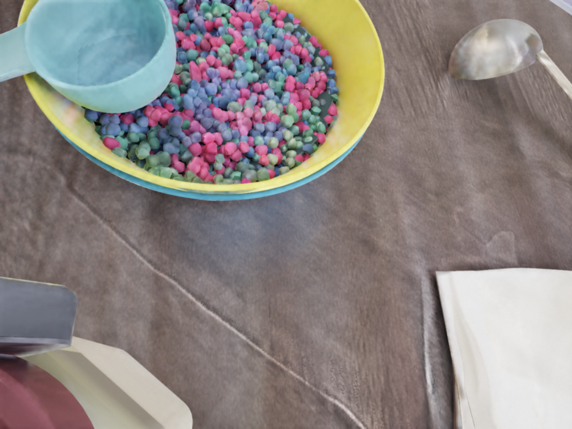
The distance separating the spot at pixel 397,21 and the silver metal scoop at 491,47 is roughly 0.094 m.
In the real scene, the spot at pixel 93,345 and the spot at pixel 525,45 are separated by 0.321 m, point to point.
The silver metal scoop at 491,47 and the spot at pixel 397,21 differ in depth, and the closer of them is the silver metal scoop at 491,47.
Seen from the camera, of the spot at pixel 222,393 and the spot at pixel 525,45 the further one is the spot at pixel 525,45.
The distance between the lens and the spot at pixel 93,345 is 0.090 m.
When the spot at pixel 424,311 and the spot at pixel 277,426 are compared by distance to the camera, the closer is the spot at pixel 277,426.
